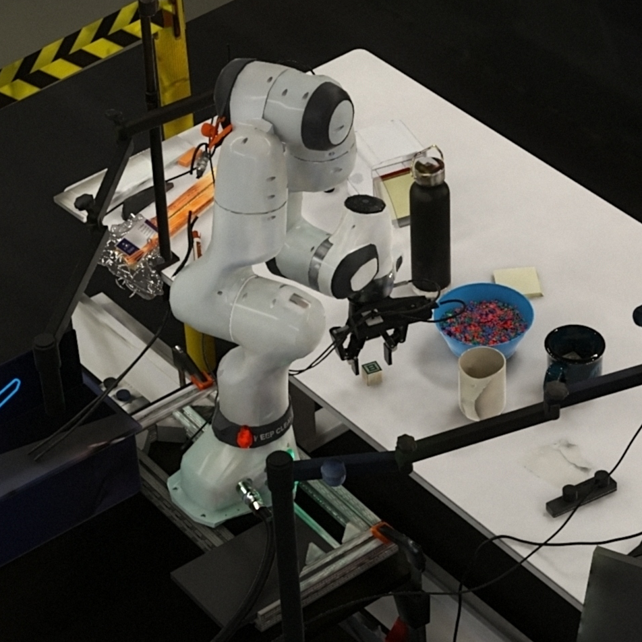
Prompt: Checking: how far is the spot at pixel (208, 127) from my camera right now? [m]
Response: I'd say 3.43 m.

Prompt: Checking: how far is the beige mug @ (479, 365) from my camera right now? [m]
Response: 3.86 m.

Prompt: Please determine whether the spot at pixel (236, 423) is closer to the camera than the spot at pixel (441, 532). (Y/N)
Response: Y.

